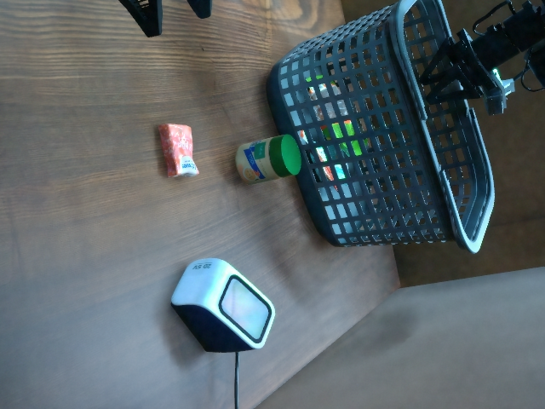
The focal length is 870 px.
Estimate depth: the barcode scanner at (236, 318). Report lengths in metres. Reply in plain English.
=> The image puts the barcode scanner at (236, 318) at a depth of 1.20 m.
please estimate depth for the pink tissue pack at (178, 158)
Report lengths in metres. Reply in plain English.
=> The pink tissue pack at (178, 158) sits 1.19 m from the camera.
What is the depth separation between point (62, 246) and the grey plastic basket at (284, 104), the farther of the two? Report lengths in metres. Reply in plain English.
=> The distance from the camera to the grey plastic basket at (284, 104) exceeds that to point (62, 246) by 0.48 m.
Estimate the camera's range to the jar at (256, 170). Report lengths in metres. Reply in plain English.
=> The distance between the lens and the jar at (256, 170) is 1.35 m.
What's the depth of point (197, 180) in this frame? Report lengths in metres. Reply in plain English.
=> Relative to the camera, point (197, 180) sits at a depth of 1.26 m.
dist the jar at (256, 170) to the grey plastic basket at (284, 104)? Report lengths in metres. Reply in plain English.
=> The Euclidean distance from the jar at (256, 170) to the grey plastic basket at (284, 104) measures 0.17 m.
